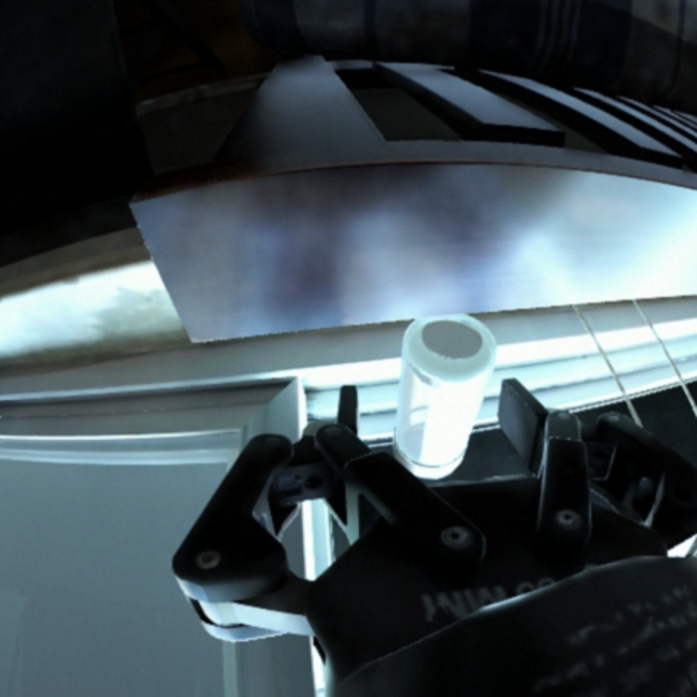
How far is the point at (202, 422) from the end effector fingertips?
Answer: 12.2 cm
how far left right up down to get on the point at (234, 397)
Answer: 10.1 cm to the left; 1.9 cm down
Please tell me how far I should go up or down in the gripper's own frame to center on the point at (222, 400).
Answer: 2.0 cm down
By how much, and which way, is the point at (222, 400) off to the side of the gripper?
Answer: 10.8 cm to the left
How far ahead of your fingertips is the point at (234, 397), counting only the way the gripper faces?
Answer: 3.6 cm
